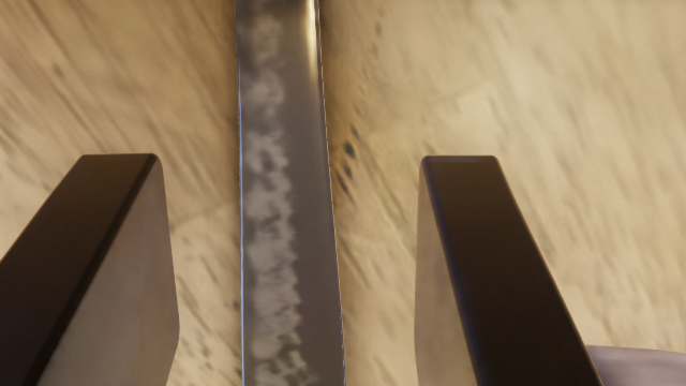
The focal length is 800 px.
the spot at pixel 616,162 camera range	4.4 inches
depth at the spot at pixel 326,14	4.1 inches
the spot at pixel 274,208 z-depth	4.2 inches
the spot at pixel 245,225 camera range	4.3 inches
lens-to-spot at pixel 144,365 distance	2.6 inches
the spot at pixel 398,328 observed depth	4.9 inches
